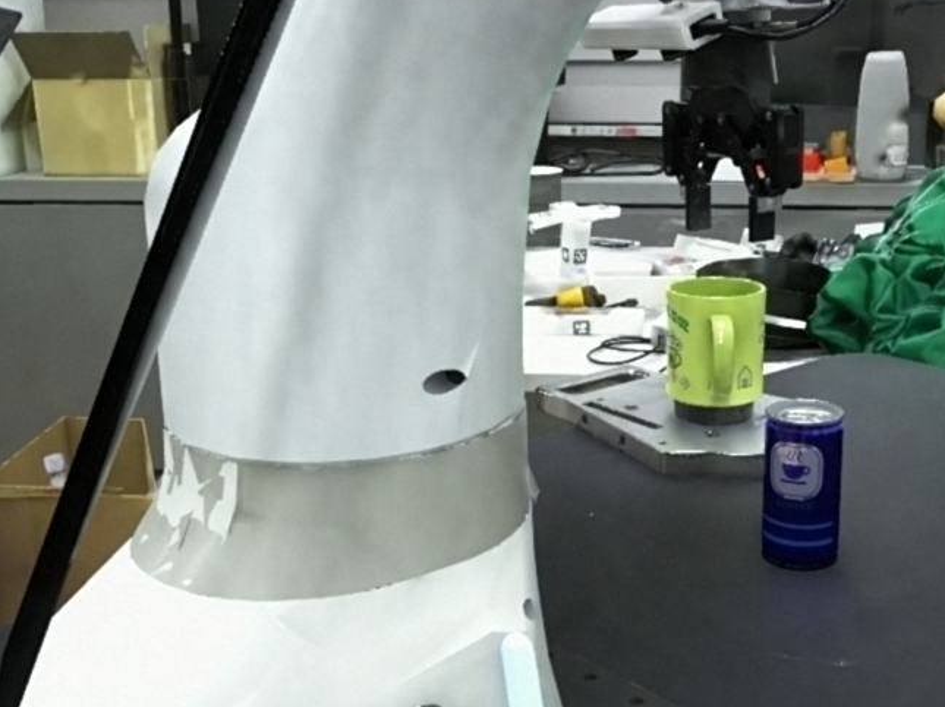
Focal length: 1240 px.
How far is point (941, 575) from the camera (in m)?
0.819
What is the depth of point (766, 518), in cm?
83.5
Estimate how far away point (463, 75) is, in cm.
31.6
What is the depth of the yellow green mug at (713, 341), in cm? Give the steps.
True size: about 8.2 cm
Endpoints: (666, 341), (762, 341)
Size in pixels = 762 - 666 = 96 px
Distance from the camera = focal length * true size / size in pixels = 1240 * 8.2 / 96 = 105.9 cm
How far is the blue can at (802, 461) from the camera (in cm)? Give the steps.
True size: about 11.6 cm
Endpoints: (799, 570), (805, 399)
Size in pixels = sqrt((805 - 799)^2 + (570 - 399)^2) = 171 px
Distance from the camera = focal length * true size / size in pixels = 1240 * 11.6 / 171 = 84.1 cm
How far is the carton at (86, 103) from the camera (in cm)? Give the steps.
True size: about 31.3 cm
Endpoints: (83, 30), (90, 177)
Size in pixels = sqrt((90 - 83)^2 + (177 - 30)^2) = 147 px
Distance from the camera = focal length * true size / size in pixels = 1240 * 31.3 / 147 = 264.0 cm
